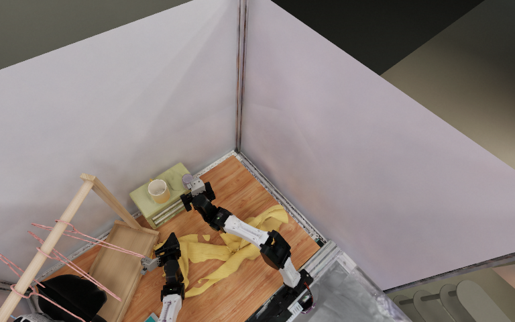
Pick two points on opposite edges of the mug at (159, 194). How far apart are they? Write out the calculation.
Actual size ≈ 11.5 cm
Opposite edges: (154, 179), (162, 203)
Size in the image = √((162 − 154)² + (203 − 179)²) = 25 px
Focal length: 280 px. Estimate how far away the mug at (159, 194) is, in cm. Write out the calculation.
Depth = focal length × actual size ÷ size in the image = 280 × 11.5 ÷ 25 = 128.8 cm
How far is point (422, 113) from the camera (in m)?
0.692
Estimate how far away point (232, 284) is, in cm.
128.7
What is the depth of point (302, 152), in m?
1.208
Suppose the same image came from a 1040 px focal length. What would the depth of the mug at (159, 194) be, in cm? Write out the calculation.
Depth = focal length × actual size ÷ size in the image = 1040 × 11.5 ÷ 25 = 478.4 cm
